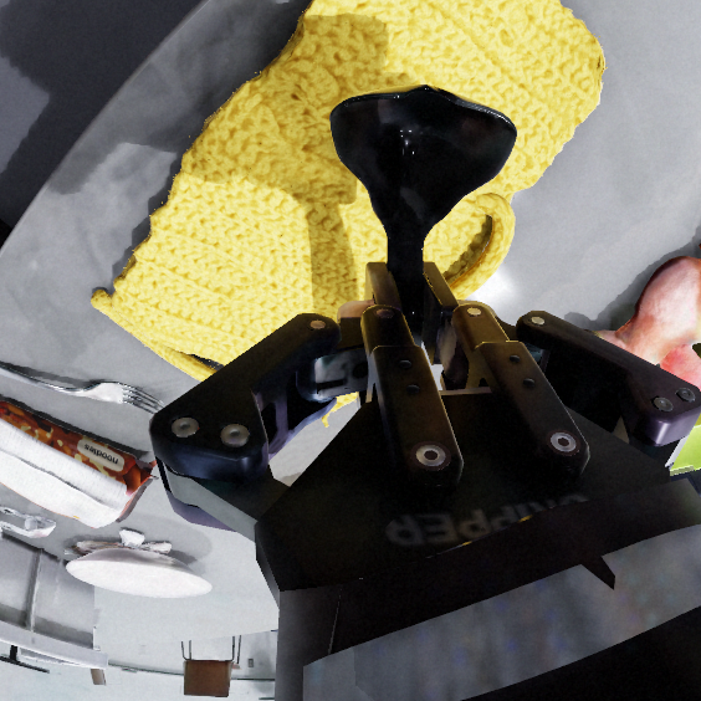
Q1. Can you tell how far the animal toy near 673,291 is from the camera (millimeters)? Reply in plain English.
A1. From where the picture was taken, the animal toy near 673,291 is about 294 millimeters away.

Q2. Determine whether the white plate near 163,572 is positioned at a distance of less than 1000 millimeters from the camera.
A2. yep

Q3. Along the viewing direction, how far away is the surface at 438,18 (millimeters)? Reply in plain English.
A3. From the look of it, the surface at 438,18 is 158 millimeters from the camera.

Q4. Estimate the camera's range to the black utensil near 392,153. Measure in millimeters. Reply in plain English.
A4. The depth of the black utensil near 392,153 is 149 millimeters.

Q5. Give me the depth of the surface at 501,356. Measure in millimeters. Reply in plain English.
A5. In camera coordinates, the surface at 501,356 has a depth of 104 millimeters.

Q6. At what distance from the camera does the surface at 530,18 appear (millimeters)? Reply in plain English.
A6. The surface at 530,18 appears at a camera distance of 158 millimeters.

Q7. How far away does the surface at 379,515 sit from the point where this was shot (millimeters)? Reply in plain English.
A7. Measured from the camera, the surface at 379,515 is 75 millimeters away.

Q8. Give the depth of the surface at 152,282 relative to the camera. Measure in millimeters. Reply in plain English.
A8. The camera sees the surface at 152,282 at a depth of 232 millimeters.

